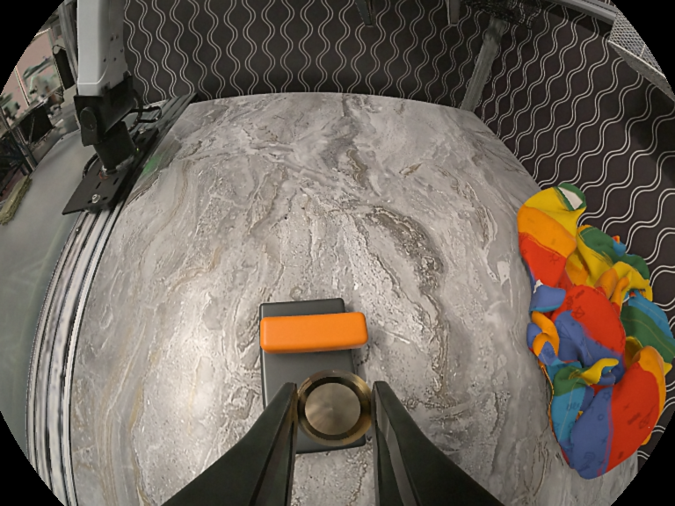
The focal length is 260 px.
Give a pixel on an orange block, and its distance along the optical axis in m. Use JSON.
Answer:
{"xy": [326, 333], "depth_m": 0.164}

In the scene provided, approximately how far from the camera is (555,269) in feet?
0.69

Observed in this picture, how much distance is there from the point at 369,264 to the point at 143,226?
26.8 centimetres

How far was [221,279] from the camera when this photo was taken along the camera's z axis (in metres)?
0.22

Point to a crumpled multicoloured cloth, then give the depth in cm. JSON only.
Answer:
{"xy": [597, 305], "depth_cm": 16.4}

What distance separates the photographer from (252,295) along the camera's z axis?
21.6 centimetres

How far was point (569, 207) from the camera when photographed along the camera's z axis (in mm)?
245

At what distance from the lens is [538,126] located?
15.21 inches

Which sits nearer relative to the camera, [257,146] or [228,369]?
[228,369]

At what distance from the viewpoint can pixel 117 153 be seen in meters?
0.26

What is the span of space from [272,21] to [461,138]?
469 millimetres

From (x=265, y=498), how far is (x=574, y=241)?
36.3 cm

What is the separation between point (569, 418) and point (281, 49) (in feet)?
2.52

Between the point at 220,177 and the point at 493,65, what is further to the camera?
the point at 493,65

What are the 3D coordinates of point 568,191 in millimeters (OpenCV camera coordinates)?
(332, -88, 257)

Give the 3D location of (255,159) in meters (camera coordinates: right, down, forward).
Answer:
(-0.113, -0.129, 0.325)

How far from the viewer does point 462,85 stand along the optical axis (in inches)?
21.42

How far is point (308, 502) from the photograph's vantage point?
0.405ft

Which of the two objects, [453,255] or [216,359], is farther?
[453,255]
